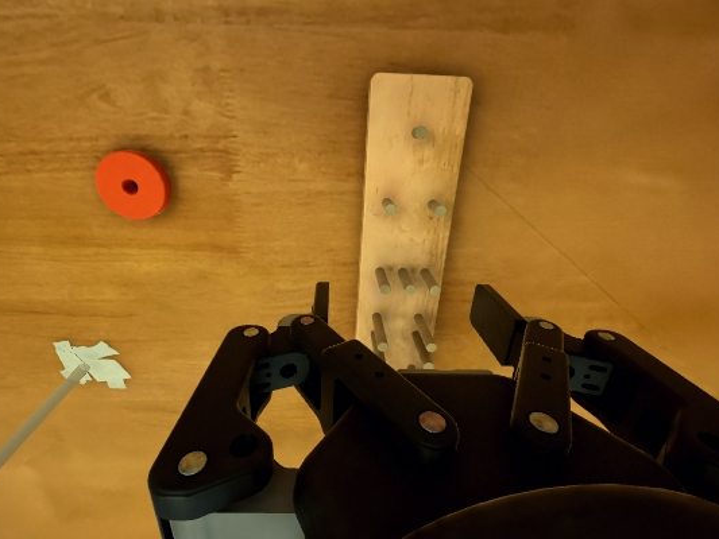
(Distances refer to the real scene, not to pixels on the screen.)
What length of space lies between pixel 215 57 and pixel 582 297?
0.270 m

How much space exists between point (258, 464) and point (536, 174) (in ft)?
0.682

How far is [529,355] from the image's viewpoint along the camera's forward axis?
0.329ft

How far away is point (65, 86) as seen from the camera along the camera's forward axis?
168 millimetres

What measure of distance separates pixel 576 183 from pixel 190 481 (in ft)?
0.773

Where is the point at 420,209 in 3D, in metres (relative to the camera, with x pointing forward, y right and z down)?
(0.193, 0.034, -0.034)

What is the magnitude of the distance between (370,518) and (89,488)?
351 millimetres

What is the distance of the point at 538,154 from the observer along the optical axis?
0.198 metres

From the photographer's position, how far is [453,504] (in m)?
0.064

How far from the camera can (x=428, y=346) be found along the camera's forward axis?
18.9cm

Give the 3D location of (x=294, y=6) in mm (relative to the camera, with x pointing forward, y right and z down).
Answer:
(163, -32, -129)

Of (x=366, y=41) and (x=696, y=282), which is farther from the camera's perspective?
(x=696, y=282)

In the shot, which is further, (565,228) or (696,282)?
(696,282)

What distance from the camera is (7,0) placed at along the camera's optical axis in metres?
0.154

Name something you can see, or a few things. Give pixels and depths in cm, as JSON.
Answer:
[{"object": "wooden peg board", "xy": [397, 152], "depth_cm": 18.1}]

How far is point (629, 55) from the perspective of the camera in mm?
182

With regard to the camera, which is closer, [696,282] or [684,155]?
[684,155]

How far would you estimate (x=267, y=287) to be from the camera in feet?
0.718
